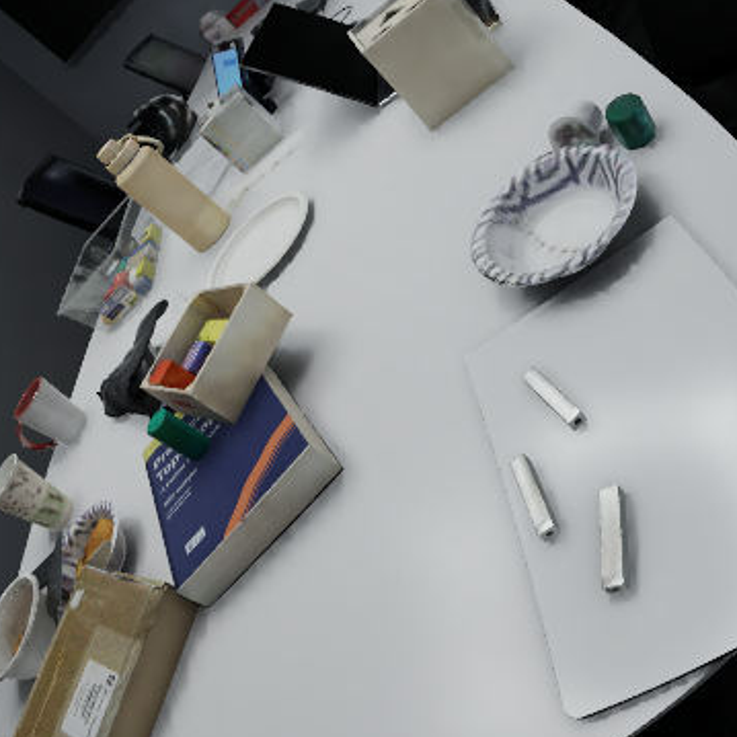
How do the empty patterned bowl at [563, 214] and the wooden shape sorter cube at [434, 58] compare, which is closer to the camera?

The empty patterned bowl

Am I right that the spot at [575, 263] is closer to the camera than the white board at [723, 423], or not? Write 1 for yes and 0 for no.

0

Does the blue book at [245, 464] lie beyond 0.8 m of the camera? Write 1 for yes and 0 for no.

0

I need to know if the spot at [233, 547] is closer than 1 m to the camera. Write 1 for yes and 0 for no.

1

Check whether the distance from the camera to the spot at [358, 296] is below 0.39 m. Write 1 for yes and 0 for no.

0

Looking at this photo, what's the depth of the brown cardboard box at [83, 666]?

Around 0.510 m

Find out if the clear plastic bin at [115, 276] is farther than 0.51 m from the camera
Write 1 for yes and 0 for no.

1

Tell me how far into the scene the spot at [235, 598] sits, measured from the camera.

Around 0.538 m

